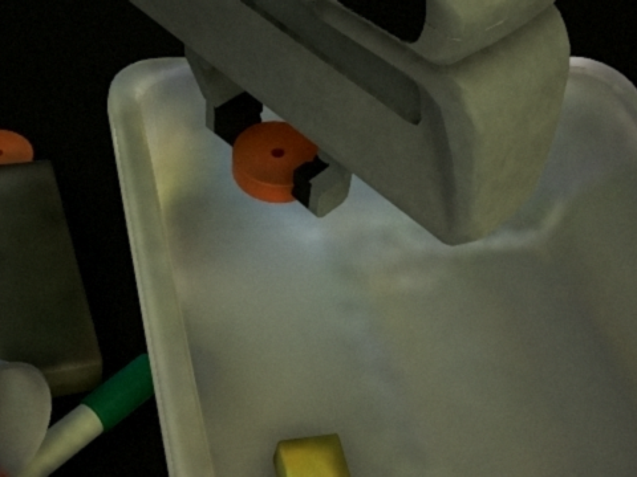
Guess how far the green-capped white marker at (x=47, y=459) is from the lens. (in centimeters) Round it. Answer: about 42 centimeters
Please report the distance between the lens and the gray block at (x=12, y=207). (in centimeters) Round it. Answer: about 50 centimeters
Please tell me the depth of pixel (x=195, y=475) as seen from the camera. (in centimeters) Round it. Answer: about 34 centimeters
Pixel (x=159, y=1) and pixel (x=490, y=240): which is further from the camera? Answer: pixel (x=490, y=240)
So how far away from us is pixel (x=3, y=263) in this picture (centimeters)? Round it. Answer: about 47 centimeters
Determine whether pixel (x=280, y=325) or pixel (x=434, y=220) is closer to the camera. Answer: pixel (x=434, y=220)
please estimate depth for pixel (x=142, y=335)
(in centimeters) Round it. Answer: about 49 centimeters
